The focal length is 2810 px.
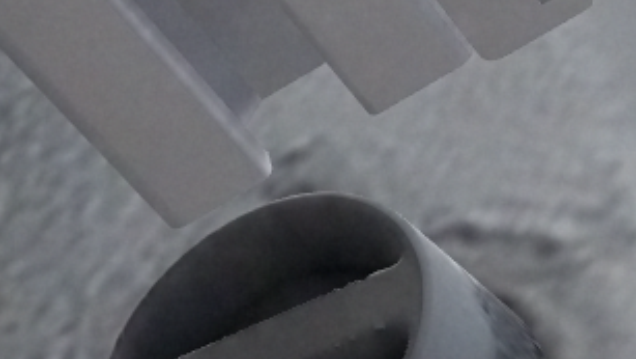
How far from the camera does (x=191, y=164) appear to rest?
0.153 m

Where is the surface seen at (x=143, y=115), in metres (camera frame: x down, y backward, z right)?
(-0.003, -0.150, -0.009)

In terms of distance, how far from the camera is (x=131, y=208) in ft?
0.990

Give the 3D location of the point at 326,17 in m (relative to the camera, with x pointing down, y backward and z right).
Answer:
(-0.009, -0.148, 0.000)

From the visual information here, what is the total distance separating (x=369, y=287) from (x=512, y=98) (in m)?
0.041

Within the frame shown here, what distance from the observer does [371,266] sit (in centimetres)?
25.8

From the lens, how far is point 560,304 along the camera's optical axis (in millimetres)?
261

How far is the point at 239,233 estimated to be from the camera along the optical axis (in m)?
0.261

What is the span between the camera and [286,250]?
26.2cm

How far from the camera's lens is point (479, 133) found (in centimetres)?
28.0

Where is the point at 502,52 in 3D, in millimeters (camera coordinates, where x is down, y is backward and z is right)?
(-7, -152, 10)

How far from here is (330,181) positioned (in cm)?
28.8

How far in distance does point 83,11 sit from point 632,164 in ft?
0.424

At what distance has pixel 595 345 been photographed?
25.6cm
